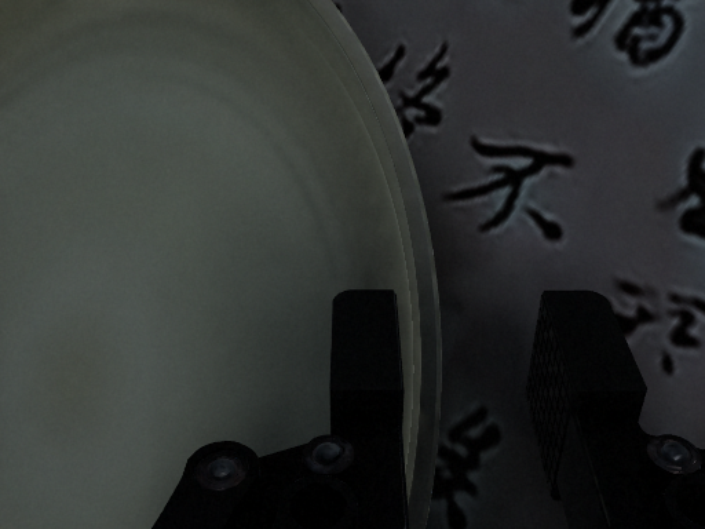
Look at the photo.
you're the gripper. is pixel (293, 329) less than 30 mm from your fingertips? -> No
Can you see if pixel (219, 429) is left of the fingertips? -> Yes
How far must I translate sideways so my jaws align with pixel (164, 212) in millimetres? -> 55 mm left to line up with pixel (164, 212).
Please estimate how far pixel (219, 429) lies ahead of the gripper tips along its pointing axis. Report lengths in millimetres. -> Pixel (219, 429) is 34 mm ahead.
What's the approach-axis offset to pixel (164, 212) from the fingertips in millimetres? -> 73 mm in the pointing direction.
